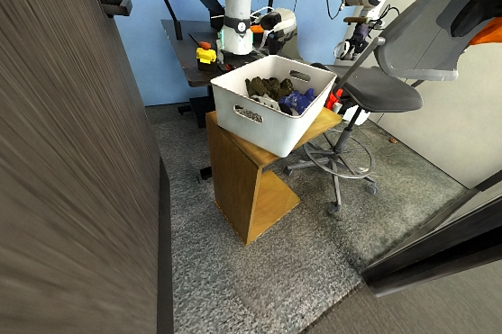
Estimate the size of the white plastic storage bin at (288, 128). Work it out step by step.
Actual span ≈ 33.4 cm
Edges: (225, 73), (314, 118)
Apparent span = sqrt((314 - 225)^2 + (118 - 73)^2) = 100 px
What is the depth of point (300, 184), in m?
1.325
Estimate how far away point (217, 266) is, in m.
0.879
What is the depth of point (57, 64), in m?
0.288
